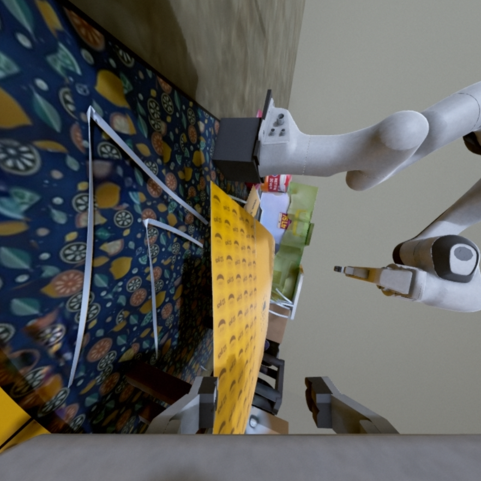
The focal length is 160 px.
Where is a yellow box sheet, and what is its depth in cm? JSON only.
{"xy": [234, 308], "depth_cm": 25.3}
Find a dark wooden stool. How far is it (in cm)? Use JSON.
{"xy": [140, 370], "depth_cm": 36.4}
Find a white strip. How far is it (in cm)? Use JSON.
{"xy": [89, 248], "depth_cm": 23.6}
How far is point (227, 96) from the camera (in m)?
0.55
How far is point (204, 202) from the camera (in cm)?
53.4
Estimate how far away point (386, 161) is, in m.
0.40
